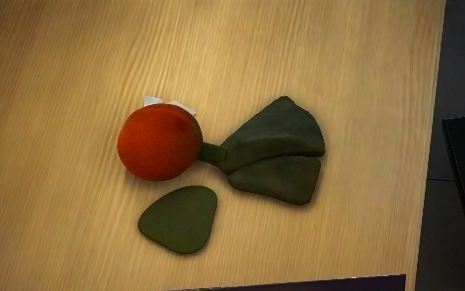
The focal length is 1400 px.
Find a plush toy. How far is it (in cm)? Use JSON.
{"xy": [164, 141], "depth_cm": 123.2}
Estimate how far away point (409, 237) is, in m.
1.230
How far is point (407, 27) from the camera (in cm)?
138.3
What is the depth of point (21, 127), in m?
1.328
